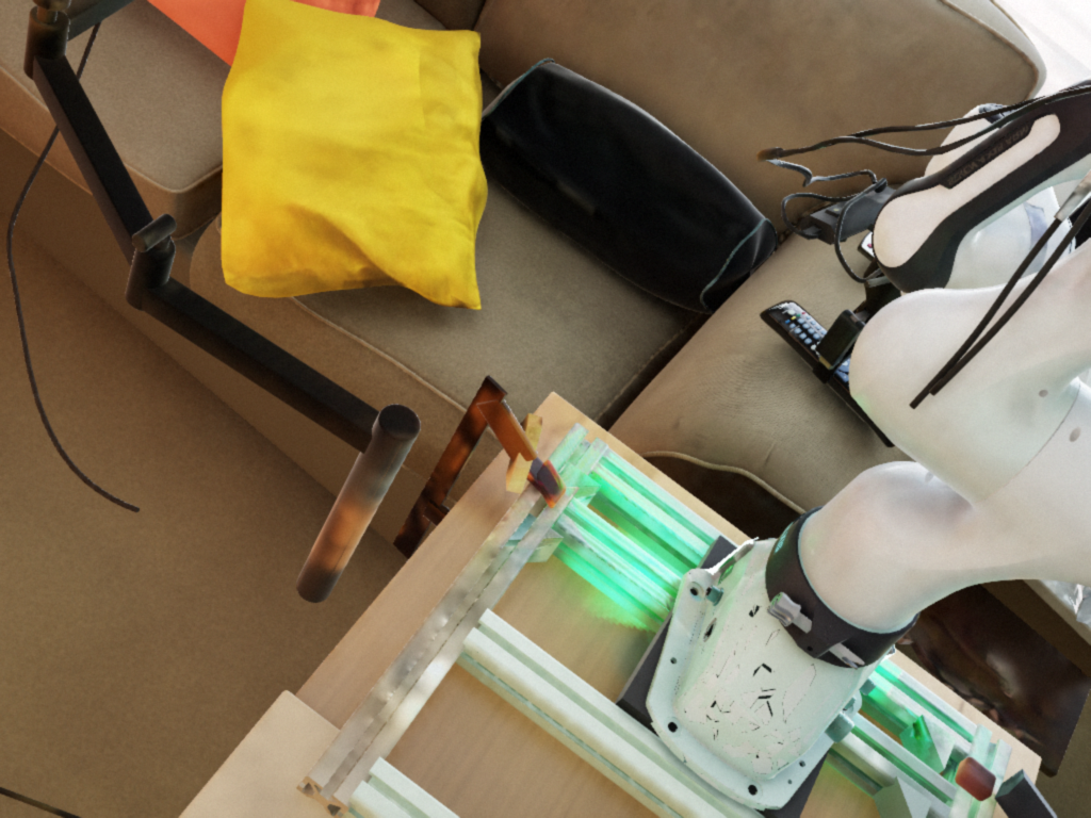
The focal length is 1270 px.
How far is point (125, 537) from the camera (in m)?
1.785
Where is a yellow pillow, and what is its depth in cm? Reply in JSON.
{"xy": [324, 151], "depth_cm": 150.1}
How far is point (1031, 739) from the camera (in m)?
1.709
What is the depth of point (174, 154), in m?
1.652
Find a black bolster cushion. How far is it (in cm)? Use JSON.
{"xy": [640, 230], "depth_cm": 174.4}
